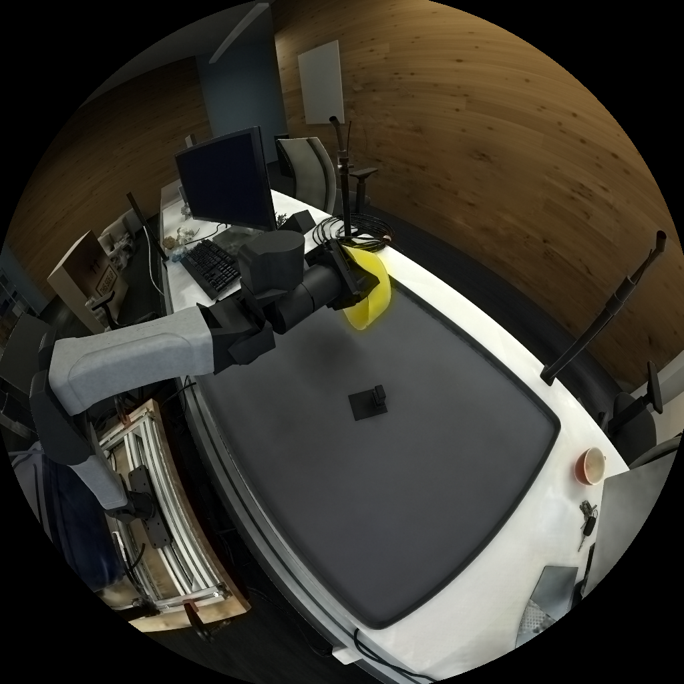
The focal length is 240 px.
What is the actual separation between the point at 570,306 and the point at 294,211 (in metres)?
2.110

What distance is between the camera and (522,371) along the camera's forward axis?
512 mm

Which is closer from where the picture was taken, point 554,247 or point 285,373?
point 285,373

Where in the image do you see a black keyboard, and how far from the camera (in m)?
[206, 257], 0.837 m

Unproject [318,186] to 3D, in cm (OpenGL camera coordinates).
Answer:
(-15.9, 107.4, -144.0)

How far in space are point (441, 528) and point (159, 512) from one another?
0.586 meters

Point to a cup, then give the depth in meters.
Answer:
(582,466), 0.297 meters

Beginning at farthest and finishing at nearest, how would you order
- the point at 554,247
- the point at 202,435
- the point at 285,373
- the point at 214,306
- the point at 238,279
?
the point at 554,247 > the point at 238,279 > the point at 202,435 > the point at 285,373 > the point at 214,306

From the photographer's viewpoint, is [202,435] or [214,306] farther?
[202,435]

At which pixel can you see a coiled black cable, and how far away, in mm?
[384,240], 825 mm

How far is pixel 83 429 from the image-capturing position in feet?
0.464

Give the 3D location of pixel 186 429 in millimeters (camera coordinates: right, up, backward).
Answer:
(-947, -535, -1206)

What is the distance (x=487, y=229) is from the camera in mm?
1661

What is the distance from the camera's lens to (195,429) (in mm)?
746

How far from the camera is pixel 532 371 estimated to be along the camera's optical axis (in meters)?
0.509

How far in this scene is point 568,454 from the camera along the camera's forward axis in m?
0.365

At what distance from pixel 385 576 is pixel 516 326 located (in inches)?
70.67

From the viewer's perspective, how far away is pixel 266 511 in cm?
36.2

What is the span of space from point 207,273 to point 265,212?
0.330m

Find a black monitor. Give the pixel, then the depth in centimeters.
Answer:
(212,166), 60.4 centimeters

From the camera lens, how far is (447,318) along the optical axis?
1.959ft
